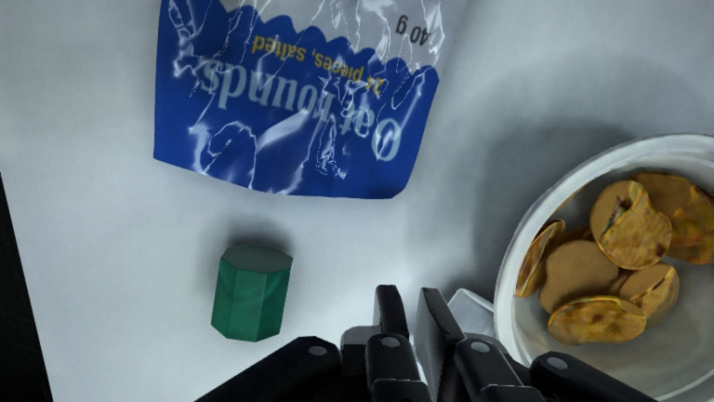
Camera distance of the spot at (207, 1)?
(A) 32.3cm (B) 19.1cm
B
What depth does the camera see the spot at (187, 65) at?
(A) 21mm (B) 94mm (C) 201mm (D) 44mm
C
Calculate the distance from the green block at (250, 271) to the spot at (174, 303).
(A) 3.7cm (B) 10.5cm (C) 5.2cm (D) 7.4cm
D
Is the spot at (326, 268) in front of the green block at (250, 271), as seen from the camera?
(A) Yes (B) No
B
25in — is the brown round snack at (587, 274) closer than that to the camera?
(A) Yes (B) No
A
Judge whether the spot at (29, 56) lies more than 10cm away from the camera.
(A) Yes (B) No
A
